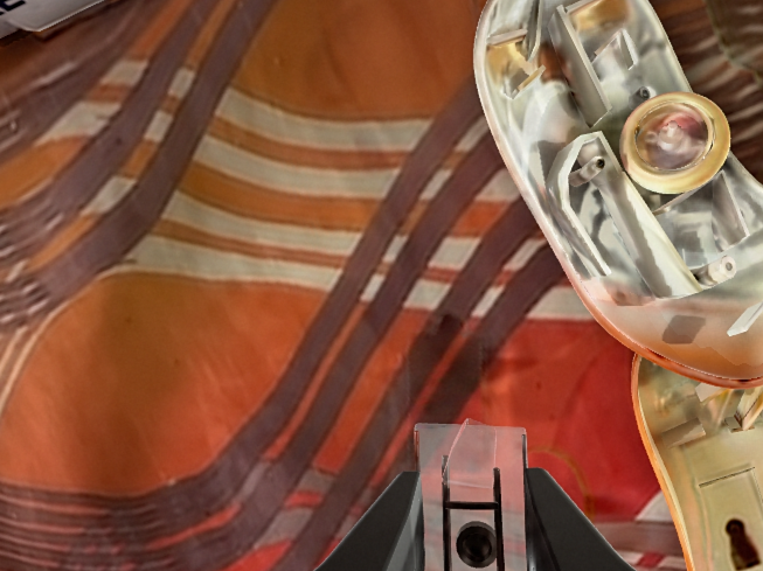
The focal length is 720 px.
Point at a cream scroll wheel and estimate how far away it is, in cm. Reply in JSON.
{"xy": [680, 150], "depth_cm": 16.2}
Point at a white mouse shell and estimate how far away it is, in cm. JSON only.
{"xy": [751, 260], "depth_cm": 16.8}
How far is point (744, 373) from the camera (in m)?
0.152
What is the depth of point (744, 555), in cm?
17.8
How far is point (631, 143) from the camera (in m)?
0.161
